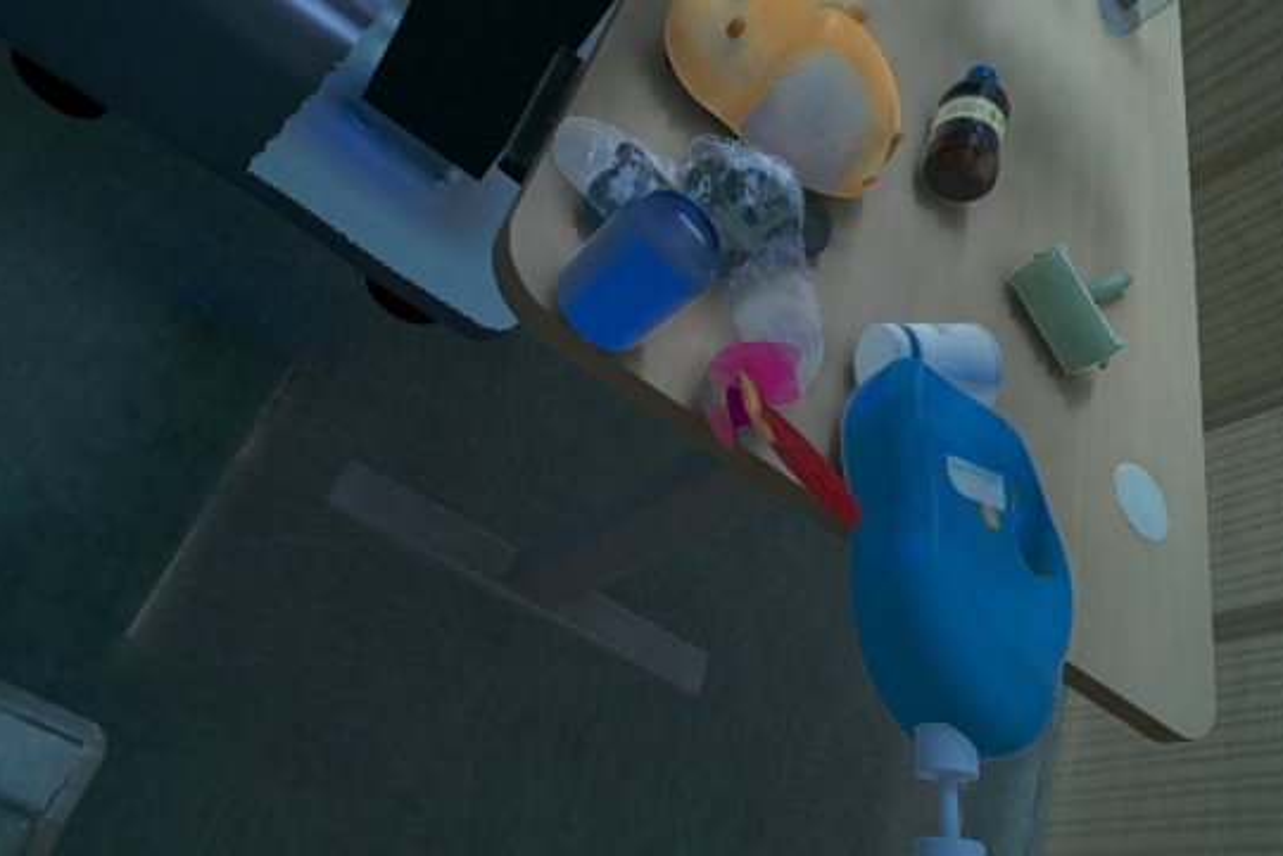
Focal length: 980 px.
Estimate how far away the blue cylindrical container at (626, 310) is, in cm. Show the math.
Physical span ≈ 9.8 cm
Edge pixels: (580, 332), (703, 209)
Span in the image = √((703 - 580)² + (332 - 209)²) = 174 px
Distance = focal length × physical span / span in the image = 980 × 9.8 / 174 = 55.2 cm
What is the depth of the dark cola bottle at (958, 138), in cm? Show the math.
Physical span ≈ 5.7 cm
Edge pixels: (931, 133), (1000, 146)
Span in the image = √((1000 - 931)² + (146 - 133)²) = 70 px
Distance = focal length × physical span / span in the image = 980 × 5.7 / 70 = 79.8 cm
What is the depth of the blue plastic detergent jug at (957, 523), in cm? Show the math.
Physical span ≈ 21.9 cm
Edge pixels: (948, 380), (971, 741)
Span in the image = √((971 - 948)² + (741 - 380)²) = 362 px
Distance = focal length × physical span / span in the image = 980 × 21.9 / 362 = 59.3 cm
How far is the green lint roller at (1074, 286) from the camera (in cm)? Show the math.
Physical span ≈ 10.2 cm
Edge pixels: (1052, 248), (1115, 354)
Span in the image = √((1115 - 1052)² + (354 - 248)²) = 123 px
Distance = focal length × physical span / span in the image = 980 × 10.2 / 123 = 81.3 cm
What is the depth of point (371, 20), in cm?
104.1
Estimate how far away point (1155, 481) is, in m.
0.87
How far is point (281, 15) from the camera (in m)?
0.97
